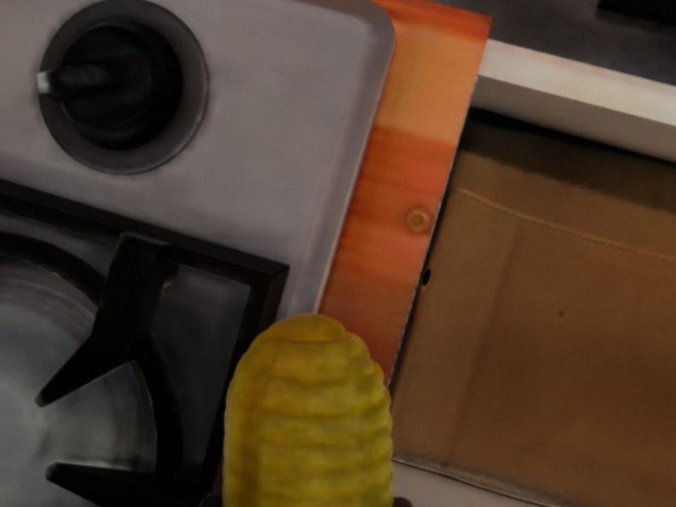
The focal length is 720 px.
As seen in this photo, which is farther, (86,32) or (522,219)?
(522,219)

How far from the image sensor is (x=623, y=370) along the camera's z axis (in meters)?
0.293

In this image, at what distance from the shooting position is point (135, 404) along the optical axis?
0.207 meters

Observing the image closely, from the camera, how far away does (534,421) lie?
299 millimetres

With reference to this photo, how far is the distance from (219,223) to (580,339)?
16.4 cm

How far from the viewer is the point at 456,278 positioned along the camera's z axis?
0.293m

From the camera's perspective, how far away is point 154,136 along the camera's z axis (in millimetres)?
199

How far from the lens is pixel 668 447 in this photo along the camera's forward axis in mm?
296

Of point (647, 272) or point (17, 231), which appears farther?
point (647, 272)

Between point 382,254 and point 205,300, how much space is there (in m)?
0.053

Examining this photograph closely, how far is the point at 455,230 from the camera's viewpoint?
289 mm

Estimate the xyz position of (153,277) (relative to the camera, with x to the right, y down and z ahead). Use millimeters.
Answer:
(-48, 6, 188)

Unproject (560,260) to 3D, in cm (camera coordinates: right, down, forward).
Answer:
(8.9, 0.3, 29.1)

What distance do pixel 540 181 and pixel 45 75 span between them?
188 millimetres

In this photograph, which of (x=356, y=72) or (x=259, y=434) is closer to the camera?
(x=259, y=434)

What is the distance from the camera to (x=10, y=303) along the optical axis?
8.07 inches

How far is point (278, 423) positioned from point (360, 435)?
0.014 meters
